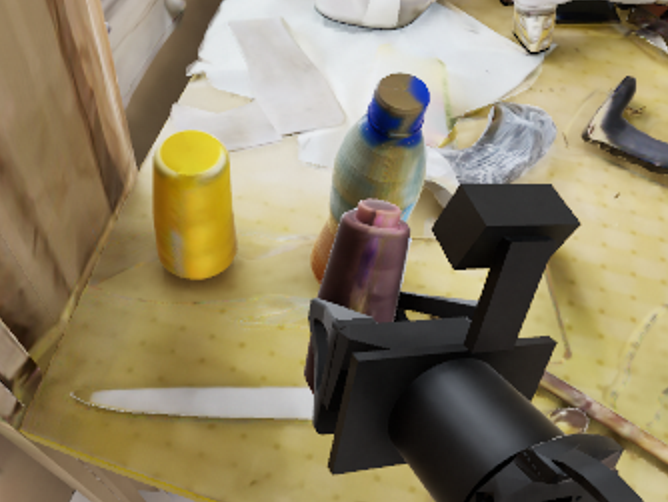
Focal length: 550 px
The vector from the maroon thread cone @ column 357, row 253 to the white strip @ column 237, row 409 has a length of 7 in.
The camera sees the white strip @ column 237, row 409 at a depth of 16 in.
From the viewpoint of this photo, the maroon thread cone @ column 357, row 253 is 12 in away.
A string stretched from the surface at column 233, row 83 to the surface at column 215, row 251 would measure 10 in.
